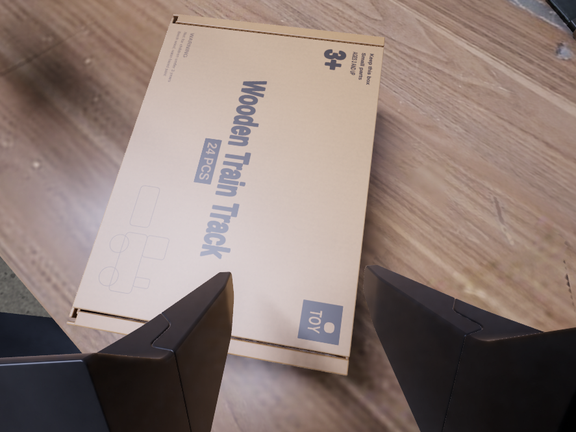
- jaw tip to the cardboard box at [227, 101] distance (cm): 13.7
- jaw tip to the surface at [320, 69] distance (cm): 15.3
- jaw tip to the surface at [143, 158] distance (cm): 13.0
